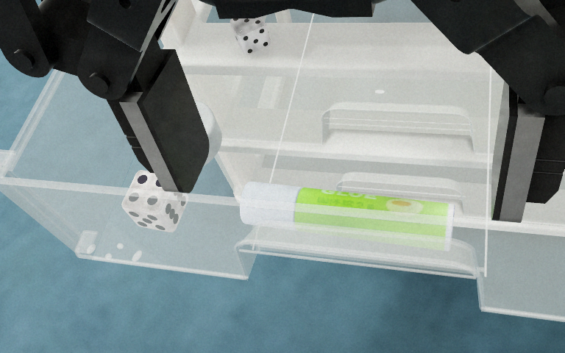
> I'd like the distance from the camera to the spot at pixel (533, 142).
Close to 11.5 centimeters.
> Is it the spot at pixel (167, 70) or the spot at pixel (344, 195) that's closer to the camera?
The spot at pixel (167, 70) is in front.
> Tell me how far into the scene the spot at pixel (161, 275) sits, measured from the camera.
34.3 centimeters.
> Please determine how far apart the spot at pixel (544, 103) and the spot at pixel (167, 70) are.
Estimated: 9.1 centimeters.
